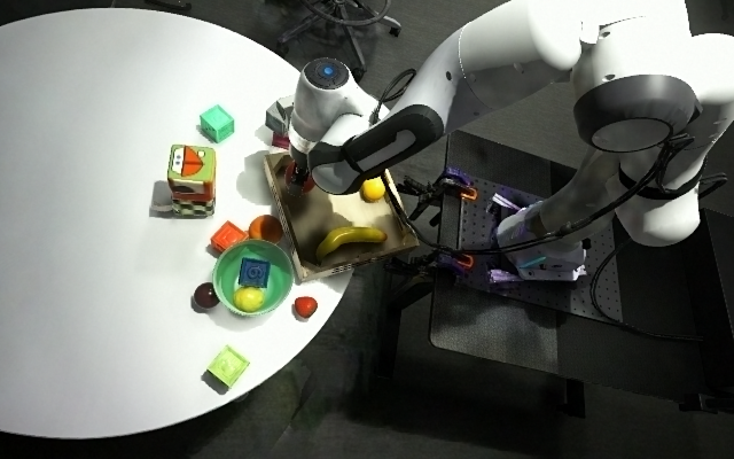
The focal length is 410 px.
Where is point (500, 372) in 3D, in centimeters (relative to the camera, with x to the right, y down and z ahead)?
(56.5, 60.4, 174.3)

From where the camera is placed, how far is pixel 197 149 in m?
0.784

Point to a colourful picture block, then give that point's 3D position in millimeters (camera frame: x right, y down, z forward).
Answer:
(194, 169), at (-321, -112, 767)

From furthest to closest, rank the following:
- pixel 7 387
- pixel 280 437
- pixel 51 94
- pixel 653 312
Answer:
1. pixel 280 437
2. pixel 653 312
3. pixel 51 94
4. pixel 7 387

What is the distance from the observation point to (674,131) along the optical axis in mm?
410

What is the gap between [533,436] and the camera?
167.3cm

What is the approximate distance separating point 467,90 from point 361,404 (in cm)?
134.0

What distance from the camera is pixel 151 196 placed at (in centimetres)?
88.3

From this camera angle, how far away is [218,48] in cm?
108.4

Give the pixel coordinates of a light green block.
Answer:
(223, 370)

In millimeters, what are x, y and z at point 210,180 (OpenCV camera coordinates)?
(-293, -91, 770)

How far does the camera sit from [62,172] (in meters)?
0.850

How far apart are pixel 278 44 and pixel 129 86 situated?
121.5 centimetres

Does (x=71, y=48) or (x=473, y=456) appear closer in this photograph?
(x=71, y=48)

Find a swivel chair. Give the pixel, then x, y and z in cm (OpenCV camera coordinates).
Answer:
[359, 10], at (-3.9, -115.0, 216.9)

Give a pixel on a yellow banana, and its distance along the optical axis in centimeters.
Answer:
(367, 233), 94.8 centimeters

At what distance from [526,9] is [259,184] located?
69.7cm

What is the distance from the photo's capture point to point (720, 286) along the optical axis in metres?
1.062

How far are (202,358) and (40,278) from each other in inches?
13.04

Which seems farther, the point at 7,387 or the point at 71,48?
the point at 71,48

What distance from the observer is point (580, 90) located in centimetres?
44.3
